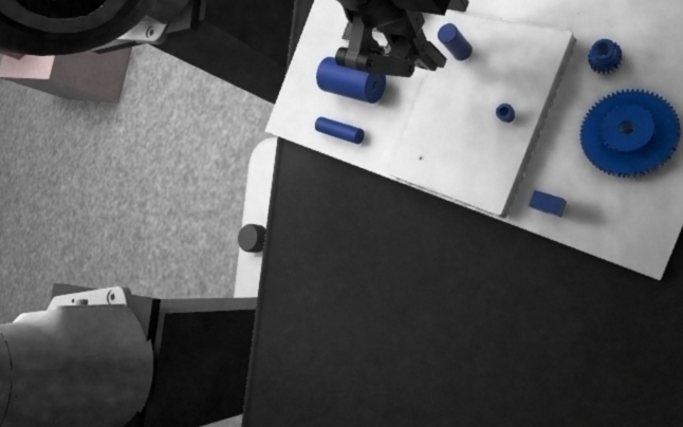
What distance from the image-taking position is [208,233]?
5.468 ft

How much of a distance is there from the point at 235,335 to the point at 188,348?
79 millimetres

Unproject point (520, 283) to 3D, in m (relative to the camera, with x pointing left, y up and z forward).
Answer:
(-0.138, -0.054, 0.394)

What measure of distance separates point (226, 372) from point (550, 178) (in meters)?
0.493

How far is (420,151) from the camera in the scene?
43.0 centimetres

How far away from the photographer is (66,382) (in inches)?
20.58

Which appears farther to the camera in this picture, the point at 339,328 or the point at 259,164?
the point at 259,164

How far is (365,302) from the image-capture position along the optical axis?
1.521 ft

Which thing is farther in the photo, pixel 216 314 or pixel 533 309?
pixel 216 314

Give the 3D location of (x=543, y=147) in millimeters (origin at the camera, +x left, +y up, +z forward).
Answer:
(-157, 51, 390)

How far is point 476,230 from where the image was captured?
0.417 metres

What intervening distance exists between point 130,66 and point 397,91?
6.046ft

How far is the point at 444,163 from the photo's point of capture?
417 millimetres

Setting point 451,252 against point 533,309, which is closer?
point 533,309

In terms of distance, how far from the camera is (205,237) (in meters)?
1.672

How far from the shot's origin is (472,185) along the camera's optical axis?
403 mm

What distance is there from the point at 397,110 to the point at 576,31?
6.29 inches
